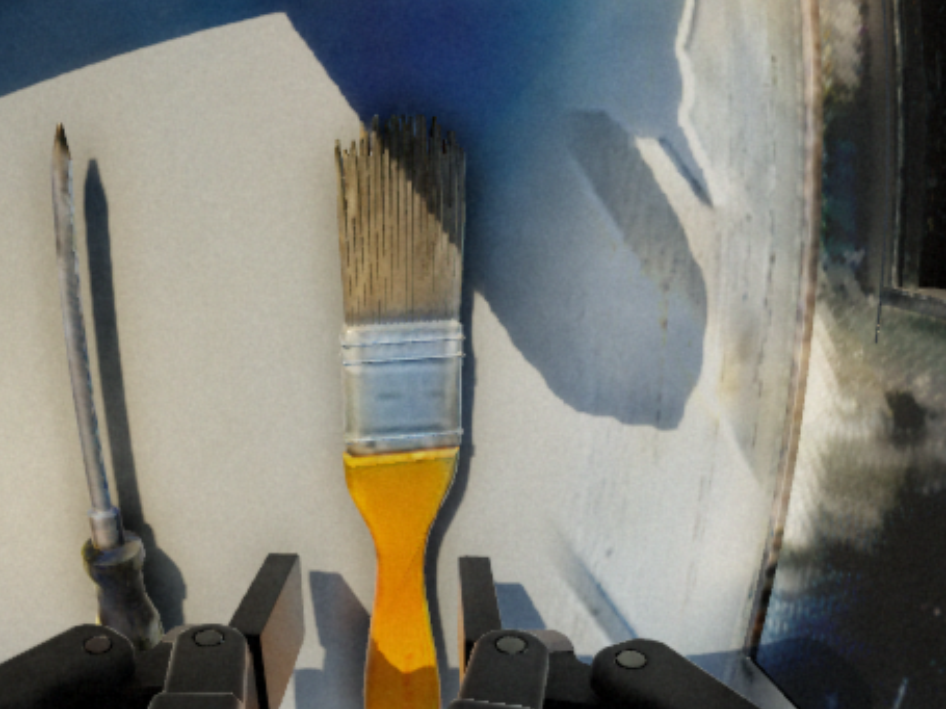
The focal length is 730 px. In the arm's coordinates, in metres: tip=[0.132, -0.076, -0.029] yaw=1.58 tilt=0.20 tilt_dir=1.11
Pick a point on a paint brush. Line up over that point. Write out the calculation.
Paint brush: at (408, 254)
Where the gripper would land: (372, 555)
Error right in the image ≈ 0.009 m
Error up in the image ≈ 0.073 m
Image right, in the arm's axes = (cos(yaw), sin(yaw)) = (cos(1.58), sin(1.58)) = (-0.009, 1.000)
Image up, in the arm's axes = (-sin(yaw), cos(yaw)) = (-1.000, -0.009)
Move = error right × image right + error up × image up = 0.009 × (-0.009, 1.000) + 0.073 × (-1.000, -0.009) = (-0.073, 0.008) m
Target = tip + move = (0.132, -0.076) + (-0.073, 0.008) = (0.059, -0.068) m
Distance to move = √((-0.073)² + 0.008²) = 0.073 m
Already lined up (within 0.02 m)? 0.073 ≥ 0.02, so no
